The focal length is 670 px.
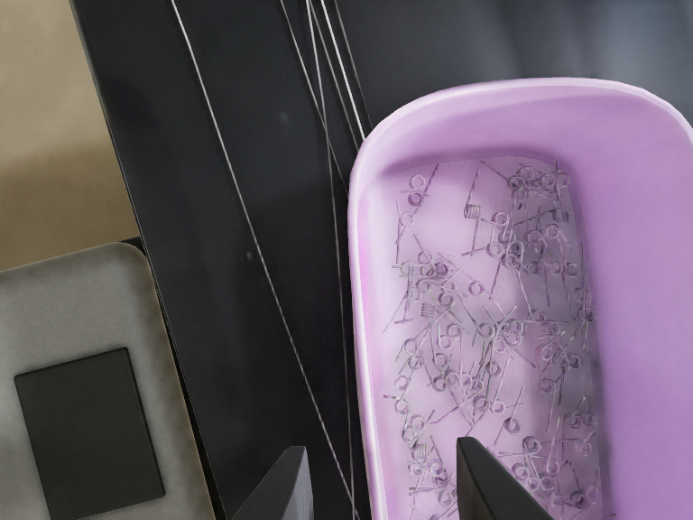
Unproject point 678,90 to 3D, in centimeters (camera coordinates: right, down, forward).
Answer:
(8.9, -4.6, 18.0)

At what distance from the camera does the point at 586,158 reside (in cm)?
16.5

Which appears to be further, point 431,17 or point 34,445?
point 34,445

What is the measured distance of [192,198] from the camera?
179mm

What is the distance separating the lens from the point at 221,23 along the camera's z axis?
0.179 m

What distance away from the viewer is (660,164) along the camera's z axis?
0.138 metres

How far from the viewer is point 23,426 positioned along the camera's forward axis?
33.78 inches

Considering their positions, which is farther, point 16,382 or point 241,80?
point 16,382

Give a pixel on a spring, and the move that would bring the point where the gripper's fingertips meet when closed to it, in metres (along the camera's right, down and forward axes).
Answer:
[540,385], offset (0.044, -0.003, 0.062)

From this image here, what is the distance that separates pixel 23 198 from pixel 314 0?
99.9 centimetres

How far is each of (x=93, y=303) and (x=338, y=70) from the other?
759 millimetres

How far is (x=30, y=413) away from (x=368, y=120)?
32.36 inches

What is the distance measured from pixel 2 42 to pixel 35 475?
2.158 feet

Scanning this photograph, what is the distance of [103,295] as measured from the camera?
85.8cm

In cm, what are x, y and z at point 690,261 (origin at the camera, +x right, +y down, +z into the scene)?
(6.9, 0.0, 13.4)

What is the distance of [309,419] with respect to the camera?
0.589ft

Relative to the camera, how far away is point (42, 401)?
33.51 inches

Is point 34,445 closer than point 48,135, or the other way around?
point 34,445
